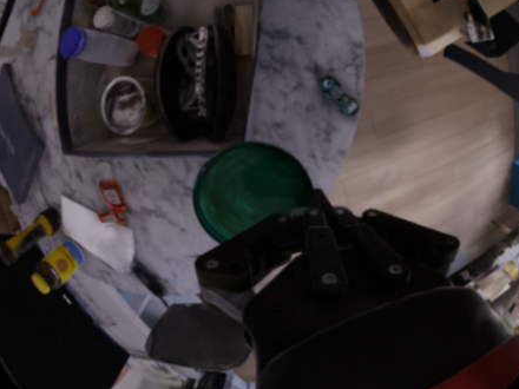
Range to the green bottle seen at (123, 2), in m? Approximately 0.195 metres.
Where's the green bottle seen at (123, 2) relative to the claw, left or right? Left.
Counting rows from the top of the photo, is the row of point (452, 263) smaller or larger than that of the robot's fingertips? Larger.
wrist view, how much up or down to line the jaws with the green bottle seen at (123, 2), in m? 0.214 metres up.
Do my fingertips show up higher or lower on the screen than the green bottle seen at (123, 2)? Lower.
